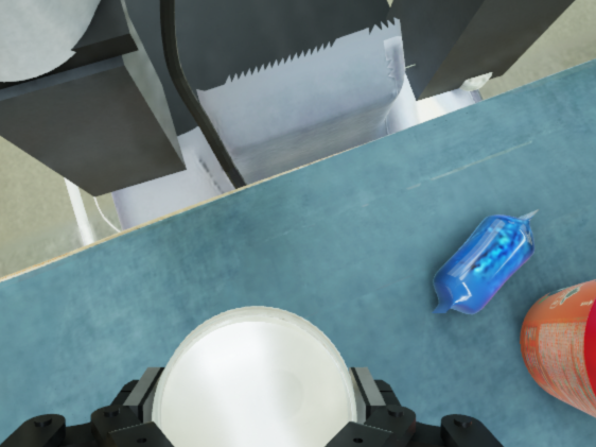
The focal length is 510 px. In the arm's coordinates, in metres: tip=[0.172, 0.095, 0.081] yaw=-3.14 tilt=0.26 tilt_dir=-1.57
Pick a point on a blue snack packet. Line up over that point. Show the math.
Blue snack packet: at (505, 244)
Going straight down, the gripper lands at: (260, 374)
Error right in the image: about 0.172 m
Error up in the image: about 0.078 m
Image right, in the arm's axes = (cos(yaw), sin(yaw)) = (cos(-3.14), sin(-3.14)) = (-1.000, -0.002)
Image up, in the arm's axes = (-sin(yaw), cos(yaw)) = (0.002, -1.000)
Move = error right * image right + error up * image up = 0.172 * (-1.000, -0.002) + 0.078 * (0.002, -1.000) = (-0.172, -0.078) m
Goal = tip + move = (0.172, 0.095) + (-0.172, -0.078) = (0.000, 0.017) m
Distance to move = sqrt((-0.172)^2 + (-0.078)^2) = 0.189 m
Lined up before moving (within 0.02 m)? 0.189 >= 0.02, so no
